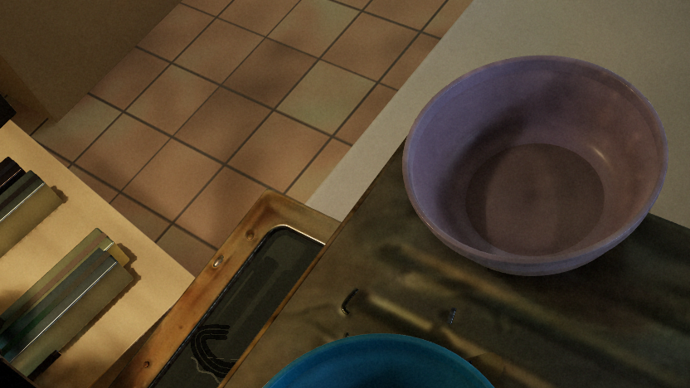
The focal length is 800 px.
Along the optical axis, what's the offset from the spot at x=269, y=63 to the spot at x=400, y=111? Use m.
-1.46m.
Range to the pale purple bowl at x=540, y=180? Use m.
0.39m.
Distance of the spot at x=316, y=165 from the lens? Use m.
2.00m.
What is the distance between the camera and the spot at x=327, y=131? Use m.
2.05m.
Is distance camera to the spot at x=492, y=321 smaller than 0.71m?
Yes.
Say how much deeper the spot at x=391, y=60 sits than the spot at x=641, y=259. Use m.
1.78m.
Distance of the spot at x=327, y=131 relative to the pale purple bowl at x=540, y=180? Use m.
1.68m.
